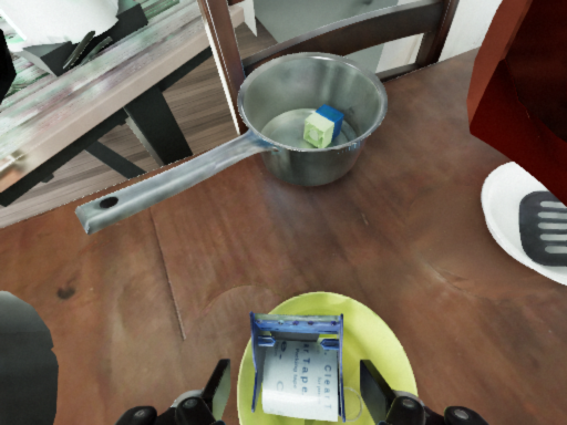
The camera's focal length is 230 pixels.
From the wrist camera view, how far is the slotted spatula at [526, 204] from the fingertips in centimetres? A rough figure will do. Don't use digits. Thirty centimetres
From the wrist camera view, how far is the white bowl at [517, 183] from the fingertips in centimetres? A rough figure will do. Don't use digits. Thirty-one centimetres
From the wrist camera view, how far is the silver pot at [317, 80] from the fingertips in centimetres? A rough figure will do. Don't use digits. Thirty-one centimetres
